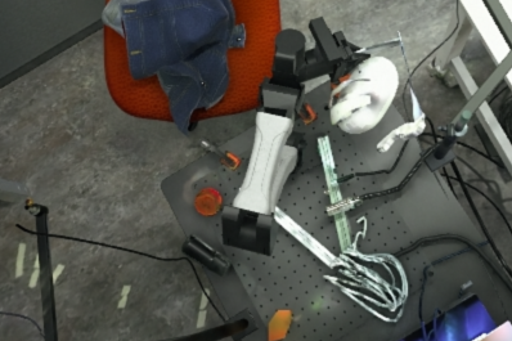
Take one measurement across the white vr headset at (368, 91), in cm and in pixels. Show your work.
Actual span ≈ 16.7 cm
Edge pixels: (337, 124), (394, 66)
Span in pixels = √((394 - 337)² + (124 - 66)²) = 81 px
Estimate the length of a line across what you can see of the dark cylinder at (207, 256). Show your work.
Actual span ≈ 11.3 cm
Edge pixels: (185, 241), (227, 269)
Span in pixels = √((227 - 185)² + (269 - 241)²) = 50 px
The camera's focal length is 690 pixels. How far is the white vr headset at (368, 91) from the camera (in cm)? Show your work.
Depth = focal length × actual span / span in pixels = 690 × 16.7 / 81 = 142.3 cm
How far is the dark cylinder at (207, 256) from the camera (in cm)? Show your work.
Depth = focal length × actual span / span in pixels = 690 × 11.3 / 50 = 155.9 cm
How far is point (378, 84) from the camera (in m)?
1.37
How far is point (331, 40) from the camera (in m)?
1.27
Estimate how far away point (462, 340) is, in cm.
138.1
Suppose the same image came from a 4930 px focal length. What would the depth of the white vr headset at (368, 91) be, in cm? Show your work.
Depth = focal length × actual span / span in pixels = 4930 × 16.7 / 81 = 1016.4 cm
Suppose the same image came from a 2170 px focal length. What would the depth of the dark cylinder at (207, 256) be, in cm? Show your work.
Depth = focal length × actual span / span in pixels = 2170 × 11.3 / 50 = 490.4 cm
